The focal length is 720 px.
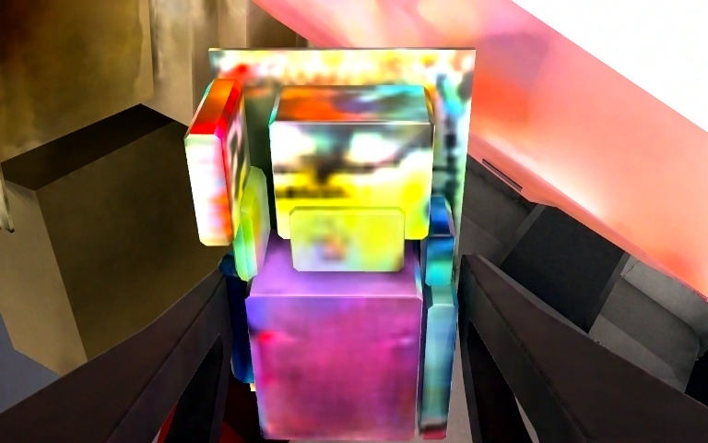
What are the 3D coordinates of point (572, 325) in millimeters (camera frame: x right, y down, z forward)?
(213, 101, 699)

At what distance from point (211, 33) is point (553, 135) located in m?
0.716

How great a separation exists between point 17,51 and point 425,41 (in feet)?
1.972

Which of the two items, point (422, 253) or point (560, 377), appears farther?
point (422, 253)

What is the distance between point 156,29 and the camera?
3.395ft

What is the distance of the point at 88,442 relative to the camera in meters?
0.084

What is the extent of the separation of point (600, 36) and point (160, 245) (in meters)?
1.190

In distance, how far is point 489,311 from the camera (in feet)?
0.402

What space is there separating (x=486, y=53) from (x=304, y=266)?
1.091ft

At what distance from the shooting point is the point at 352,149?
4.96 inches

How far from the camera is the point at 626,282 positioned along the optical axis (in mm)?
1042

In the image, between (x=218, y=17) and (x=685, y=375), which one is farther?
(x=218, y=17)

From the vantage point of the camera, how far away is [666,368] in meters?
0.951

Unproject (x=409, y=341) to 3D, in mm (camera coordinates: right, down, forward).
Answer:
(11, 24, 141)

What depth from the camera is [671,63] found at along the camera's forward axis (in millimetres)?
378

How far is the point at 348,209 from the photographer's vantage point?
0.132 meters

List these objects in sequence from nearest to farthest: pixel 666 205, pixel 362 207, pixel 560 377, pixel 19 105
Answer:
pixel 560 377
pixel 362 207
pixel 666 205
pixel 19 105
